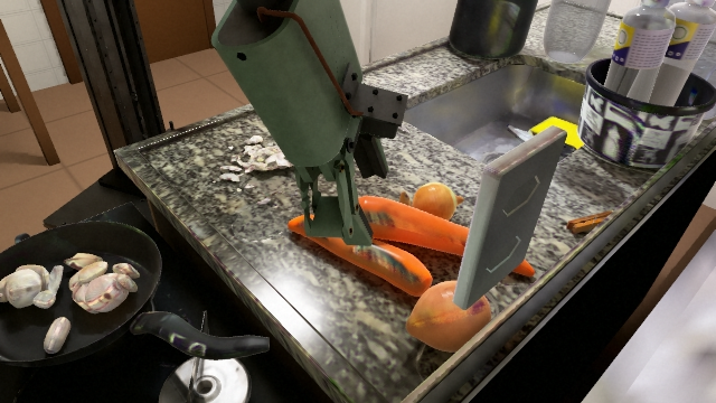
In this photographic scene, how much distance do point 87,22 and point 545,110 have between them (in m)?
1.016

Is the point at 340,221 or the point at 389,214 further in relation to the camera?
the point at 389,214

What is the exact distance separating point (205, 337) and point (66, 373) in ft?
0.579

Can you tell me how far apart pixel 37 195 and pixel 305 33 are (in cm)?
209.4

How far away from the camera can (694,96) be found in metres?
0.695

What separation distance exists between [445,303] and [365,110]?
0.186 m

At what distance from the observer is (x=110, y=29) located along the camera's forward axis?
1165mm

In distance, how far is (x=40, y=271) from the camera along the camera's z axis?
0.494 meters

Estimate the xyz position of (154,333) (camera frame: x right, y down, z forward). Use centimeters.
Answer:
(-18.3, 11.8, 43.6)

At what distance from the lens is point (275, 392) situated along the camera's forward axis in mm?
475

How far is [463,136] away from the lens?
0.967m

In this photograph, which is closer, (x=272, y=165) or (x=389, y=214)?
(x=389, y=214)

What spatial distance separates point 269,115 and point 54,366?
373mm

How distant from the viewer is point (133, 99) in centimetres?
125.3

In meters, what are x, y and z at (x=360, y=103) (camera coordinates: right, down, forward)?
(0.002, -0.063, 0.311)

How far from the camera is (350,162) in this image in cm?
33.1

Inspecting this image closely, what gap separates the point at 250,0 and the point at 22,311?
432 mm

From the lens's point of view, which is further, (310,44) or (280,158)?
(280,158)

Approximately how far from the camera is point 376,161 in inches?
16.11

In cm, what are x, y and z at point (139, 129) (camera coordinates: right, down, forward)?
(-60.5, -19.9, 133.9)

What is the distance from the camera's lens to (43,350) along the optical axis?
18.01 inches

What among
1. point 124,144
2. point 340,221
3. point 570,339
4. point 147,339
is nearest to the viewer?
point 340,221

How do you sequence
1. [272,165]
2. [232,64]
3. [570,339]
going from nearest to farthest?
[232,64], [272,165], [570,339]
